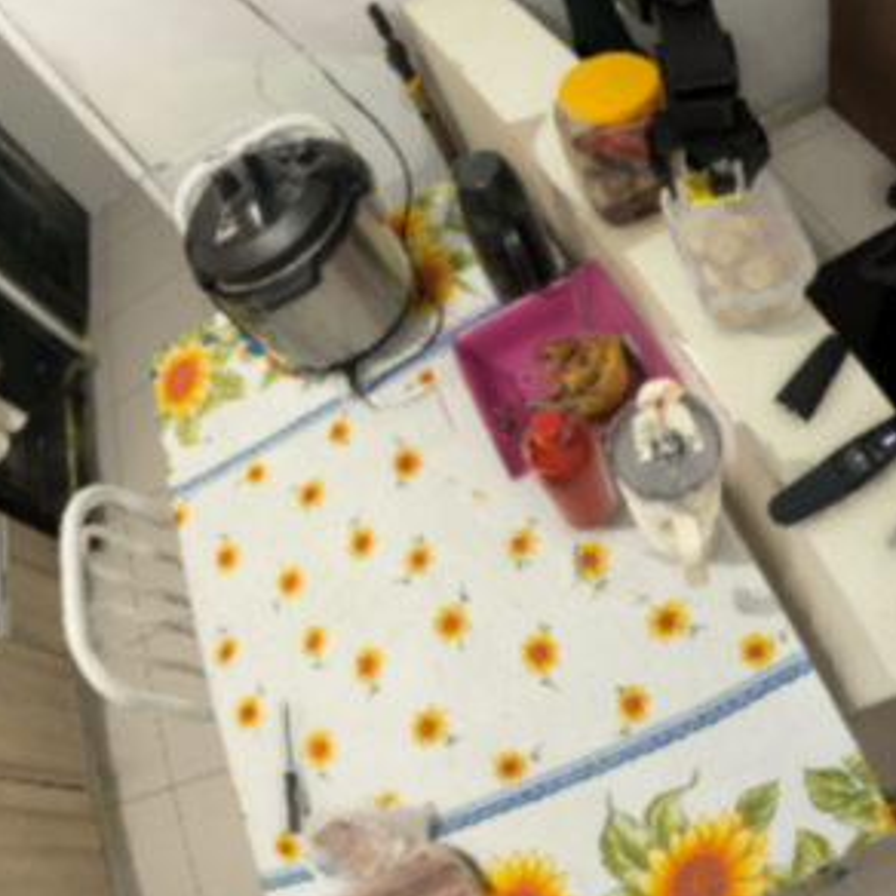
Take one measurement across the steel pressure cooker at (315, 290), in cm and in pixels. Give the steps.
Physical span ≈ 27.3 cm
Edges: (246, 337), (395, 237)
Apparent span = sqrt((395 - 246)^2 + (337 - 237)^2) = 179 px
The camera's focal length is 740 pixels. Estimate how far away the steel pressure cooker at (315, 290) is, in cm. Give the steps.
Depth = focal length * physical span / apparent span = 740 * 27.3 / 179 = 112.9 cm
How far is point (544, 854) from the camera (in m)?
0.711
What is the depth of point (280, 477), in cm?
110.5
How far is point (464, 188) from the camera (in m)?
0.883
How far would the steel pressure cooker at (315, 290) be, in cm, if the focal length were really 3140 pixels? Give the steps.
Depth = focal length * physical span / apparent span = 3140 * 27.3 / 179 = 478.9 cm
